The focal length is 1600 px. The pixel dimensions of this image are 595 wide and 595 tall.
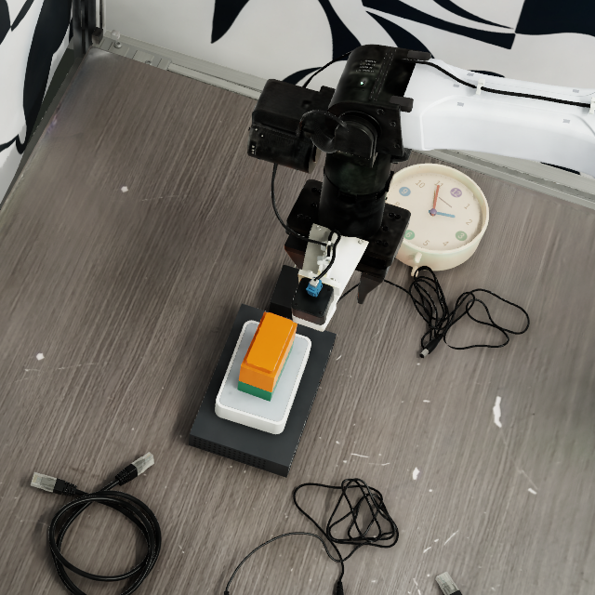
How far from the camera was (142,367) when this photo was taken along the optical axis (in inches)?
62.69

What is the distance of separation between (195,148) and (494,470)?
0.481 metres

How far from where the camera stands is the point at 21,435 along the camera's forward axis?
1540 millimetres

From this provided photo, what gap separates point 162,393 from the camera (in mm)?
1579

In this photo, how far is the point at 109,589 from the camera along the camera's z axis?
1.466 meters

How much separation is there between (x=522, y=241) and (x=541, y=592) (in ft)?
1.311

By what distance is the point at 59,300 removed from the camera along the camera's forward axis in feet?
5.328

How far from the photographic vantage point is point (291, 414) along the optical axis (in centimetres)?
155.1

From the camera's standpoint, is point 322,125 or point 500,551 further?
point 500,551

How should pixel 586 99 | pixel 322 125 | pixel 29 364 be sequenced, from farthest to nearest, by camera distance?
pixel 29 364 > pixel 322 125 > pixel 586 99

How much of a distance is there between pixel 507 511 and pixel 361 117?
1.498 ft

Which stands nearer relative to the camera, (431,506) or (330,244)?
(330,244)

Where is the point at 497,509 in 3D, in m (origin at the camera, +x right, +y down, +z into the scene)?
(0.193, 0.205, 1.547)

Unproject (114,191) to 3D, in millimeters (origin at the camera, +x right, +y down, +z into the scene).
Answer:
(-194, -113, 1702)

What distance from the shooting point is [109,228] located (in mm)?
1676

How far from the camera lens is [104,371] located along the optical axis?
158.6 centimetres

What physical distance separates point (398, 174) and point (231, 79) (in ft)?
0.882
